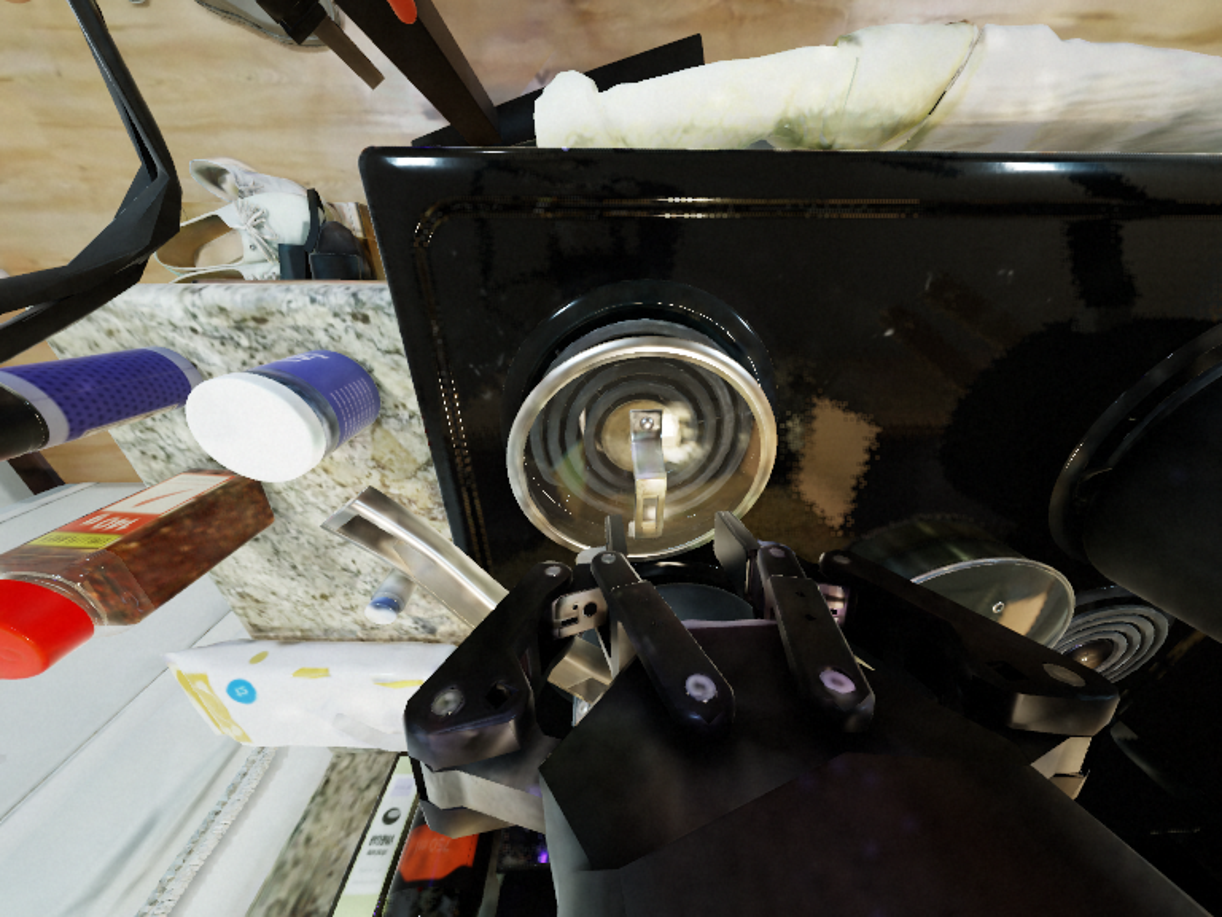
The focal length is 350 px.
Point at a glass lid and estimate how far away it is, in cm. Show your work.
Position in the image: (616, 424)
Edges: (507, 448), (776, 448)
Apparent size = 776 - 507 = 269 px
Real size: about 17.1 cm
Distance from the camera = focal length * real size / apparent size = 350 * 17.1 / 269 = 22.2 cm
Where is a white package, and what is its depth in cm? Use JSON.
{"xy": [282, 709], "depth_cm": 36.8}
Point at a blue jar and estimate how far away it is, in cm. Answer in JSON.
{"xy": [358, 405], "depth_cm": 25.1}
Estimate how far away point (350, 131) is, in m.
0.845
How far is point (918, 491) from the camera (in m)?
0.276
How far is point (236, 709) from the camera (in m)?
0.366
